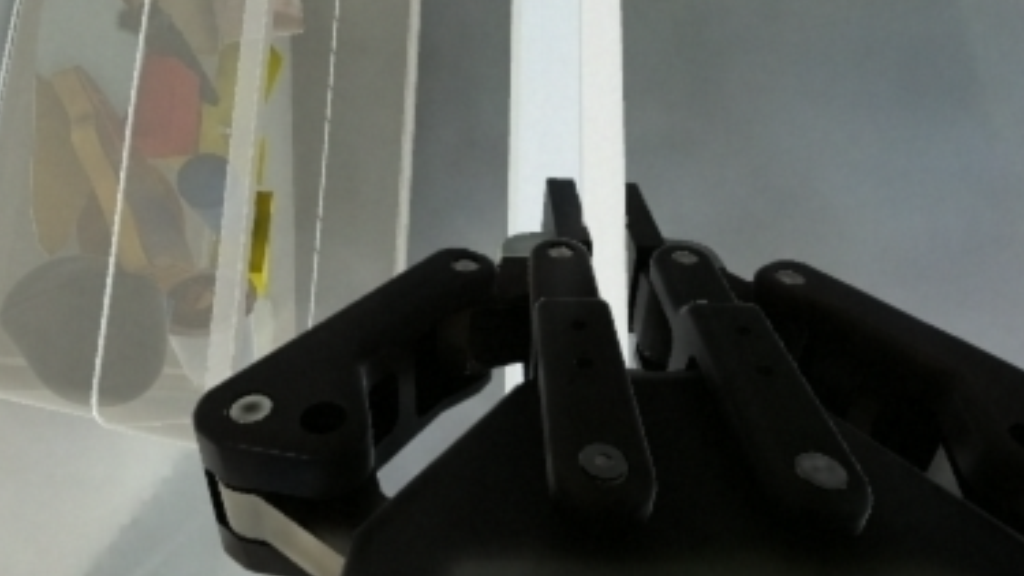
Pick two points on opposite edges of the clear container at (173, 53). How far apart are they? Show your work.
Physical span ≈ 21.4 cm
Opposite edges: (13, 8), (414, 87)
Span in pixels = √((414 − 13)² + (87 − 8)²) = 409 px
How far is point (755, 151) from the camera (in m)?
0.47
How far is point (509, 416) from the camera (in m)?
0.09
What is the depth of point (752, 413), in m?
0.08
